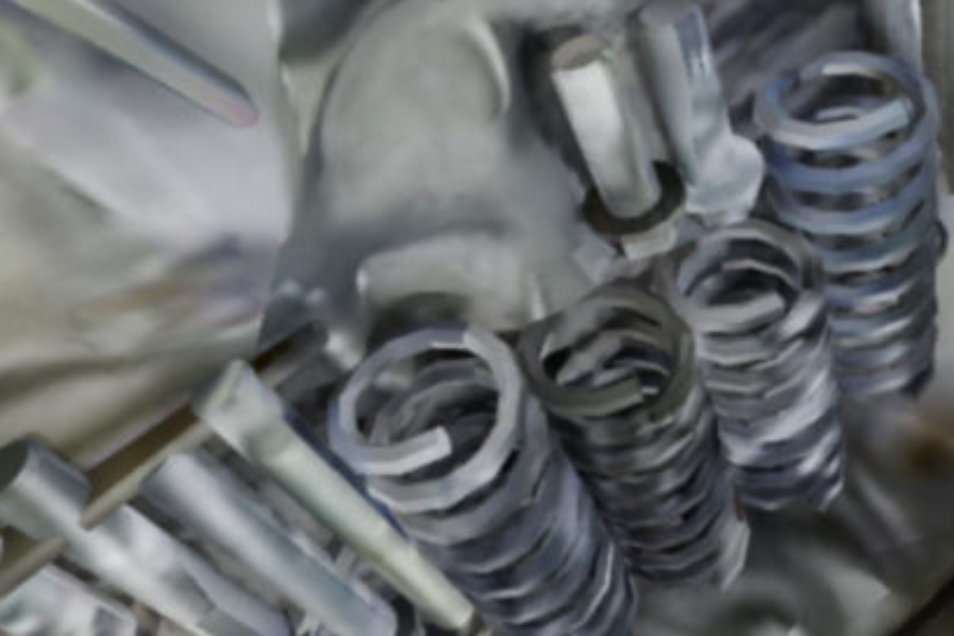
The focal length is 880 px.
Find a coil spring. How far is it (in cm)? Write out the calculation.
Location: (499, 611)
Edge pixels: (430, 556), (560, 446)
Span in the image = sqrt((560 - 430)**2 + (556 - 446)**2) = 170 px
True span ~ 1.5 cm
Depth = focal length * true span / span in the image = 880 * 1.5 / 170 = 7.8 cm
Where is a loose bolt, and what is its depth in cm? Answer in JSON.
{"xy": [681, 40], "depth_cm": 6.7}
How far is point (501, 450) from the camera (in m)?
0.068
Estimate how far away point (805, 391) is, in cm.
8.6
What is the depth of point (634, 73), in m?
0.075
